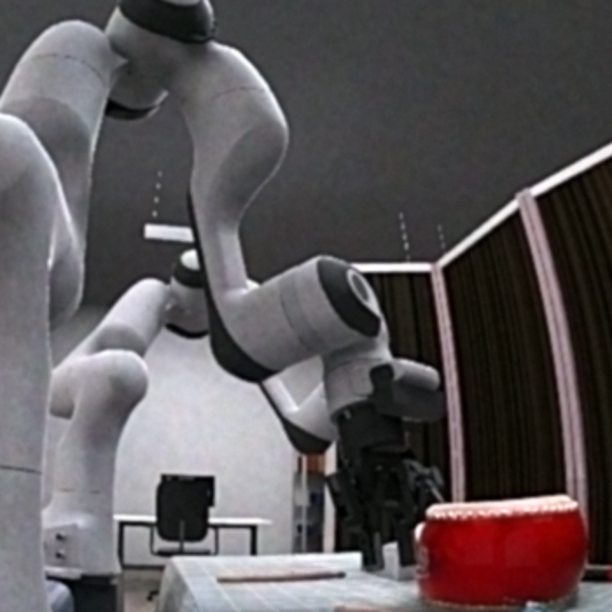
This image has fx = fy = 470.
Weighing the surface at column 165, row 320 against the surface at column 313, row 577 for camera distance, the nearer is the surface at column 313, row 577.
In this image, the depth of the surface at column 212, row 343 is roughly 49.6 cm.
The surface at column 350, row 280 sits 47.0 cm from the camera.
The surface at column 212, row 343 and the surface at column 299, row 359 sit about 9.6 cm from each other.
In the real scene, the surface at column 161, row 46 and the surface at column 215, row 133 are separated by 12.7 cm, point to point.
The surface at column 215, row 133 is at a depth of 49.6 cm.
The z-distance from the camera to the surface at column 299, row 359 is 49.1 cm.
